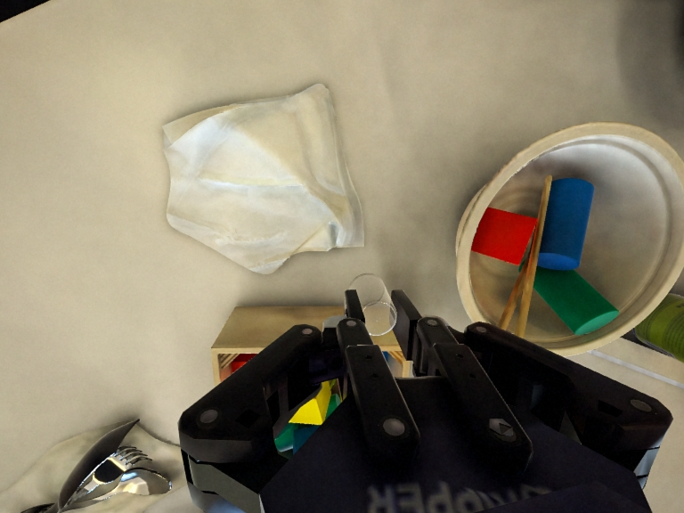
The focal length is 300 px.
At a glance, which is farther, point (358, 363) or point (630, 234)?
point (630, 234)

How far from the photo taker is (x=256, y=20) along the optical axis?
0.194m

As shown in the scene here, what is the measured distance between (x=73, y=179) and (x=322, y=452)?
10.05 inches

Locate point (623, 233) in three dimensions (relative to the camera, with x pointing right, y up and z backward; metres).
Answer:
(0.205, 0.016, -0.222)

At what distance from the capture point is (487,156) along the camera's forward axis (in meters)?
0.229

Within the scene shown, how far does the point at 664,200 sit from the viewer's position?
194 mm

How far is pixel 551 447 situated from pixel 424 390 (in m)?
0.032

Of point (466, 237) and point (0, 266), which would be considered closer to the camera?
point (466, 237)

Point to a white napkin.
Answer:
[257,199]

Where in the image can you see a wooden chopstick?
[522,313]

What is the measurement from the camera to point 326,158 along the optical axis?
0.707 feet

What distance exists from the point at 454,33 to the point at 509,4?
4.0 centimetres

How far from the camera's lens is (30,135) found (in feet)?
0.658

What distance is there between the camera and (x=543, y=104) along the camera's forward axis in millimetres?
222

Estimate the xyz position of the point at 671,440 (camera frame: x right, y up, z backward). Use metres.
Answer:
(0.279, -0.156, -0.259)

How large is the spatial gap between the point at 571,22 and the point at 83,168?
356mm

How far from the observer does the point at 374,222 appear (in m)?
0.236

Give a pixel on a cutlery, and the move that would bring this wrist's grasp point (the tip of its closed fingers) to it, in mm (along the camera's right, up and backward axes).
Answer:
(110,471), offset (-234, -174, -103)

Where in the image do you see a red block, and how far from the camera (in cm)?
(493, 232), 18.6 cm

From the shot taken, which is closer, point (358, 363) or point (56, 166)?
point (358, 363)

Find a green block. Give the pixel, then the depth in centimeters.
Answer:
[569, 286], 21.1 centimeters

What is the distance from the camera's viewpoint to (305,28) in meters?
0.197
